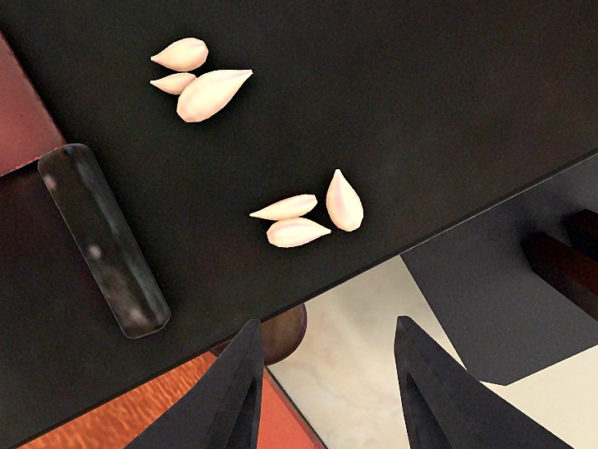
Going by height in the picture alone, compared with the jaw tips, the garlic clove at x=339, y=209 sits higher.
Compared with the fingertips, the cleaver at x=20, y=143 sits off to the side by 15.6cm left.
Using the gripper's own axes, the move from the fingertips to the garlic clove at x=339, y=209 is 1.0cm right, 1.1cm down and 9.8cm forward.
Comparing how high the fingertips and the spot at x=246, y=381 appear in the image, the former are higher.
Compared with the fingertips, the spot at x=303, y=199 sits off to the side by 0.9cm left.
